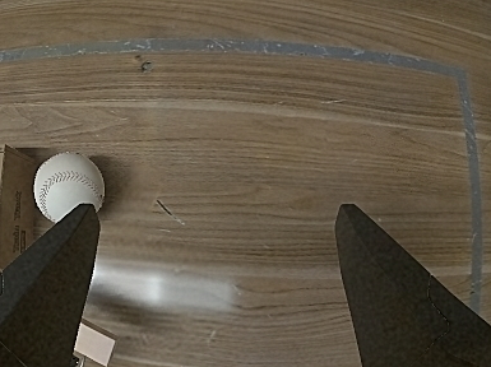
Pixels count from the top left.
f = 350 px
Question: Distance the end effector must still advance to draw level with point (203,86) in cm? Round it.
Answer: roughly 29 cm

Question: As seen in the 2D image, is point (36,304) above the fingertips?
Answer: no

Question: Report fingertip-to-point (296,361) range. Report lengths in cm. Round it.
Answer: roughly 30 cm

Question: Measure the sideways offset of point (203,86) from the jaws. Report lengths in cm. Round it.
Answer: left by 2 cm

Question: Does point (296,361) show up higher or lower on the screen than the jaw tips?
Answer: lower

